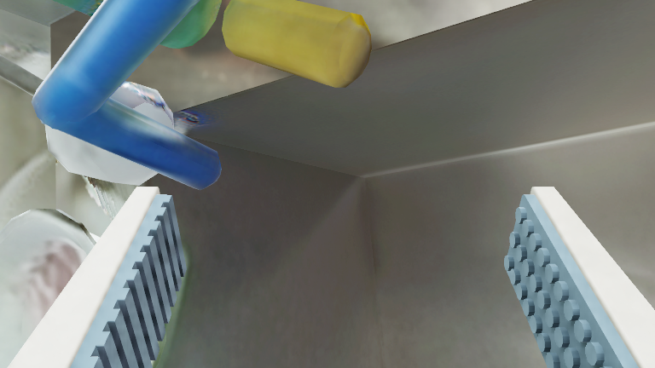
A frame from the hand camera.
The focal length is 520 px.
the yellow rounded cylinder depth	262mm.
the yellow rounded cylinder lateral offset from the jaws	Left 11mm.
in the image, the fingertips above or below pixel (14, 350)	Above.
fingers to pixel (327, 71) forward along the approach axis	163mm.
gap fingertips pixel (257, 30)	197mm.
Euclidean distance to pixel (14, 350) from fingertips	351mm.
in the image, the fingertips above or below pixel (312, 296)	Above.
